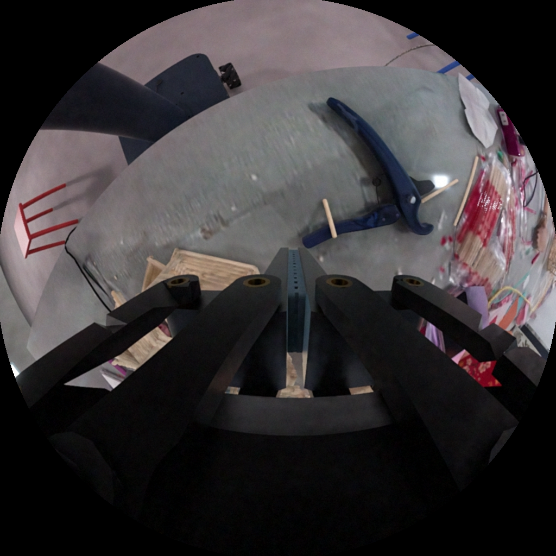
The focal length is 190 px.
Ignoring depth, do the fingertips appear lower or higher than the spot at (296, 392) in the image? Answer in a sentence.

In the image, the fingertips appear higher than the spot at (296, 392).

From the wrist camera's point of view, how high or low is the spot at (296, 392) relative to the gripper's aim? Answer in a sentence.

For the arm to point straight at the spot at (296, 392), its up/down shift in the gripper's own frame is 14.1 centimeters down.

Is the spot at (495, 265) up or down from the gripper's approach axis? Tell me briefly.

Move the gripper down.

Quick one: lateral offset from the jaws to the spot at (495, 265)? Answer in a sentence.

Measured sideways from the fingers, the position of the spot at (495, 265) is 41.5 centimeters to the right.

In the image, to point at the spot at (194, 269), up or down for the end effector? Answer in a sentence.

Going by the hand-eye camera, the hand must shift toward the spot at (194, 269) down.

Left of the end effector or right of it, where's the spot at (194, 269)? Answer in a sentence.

To reach the spot at (194, 269), the hand has to go left.

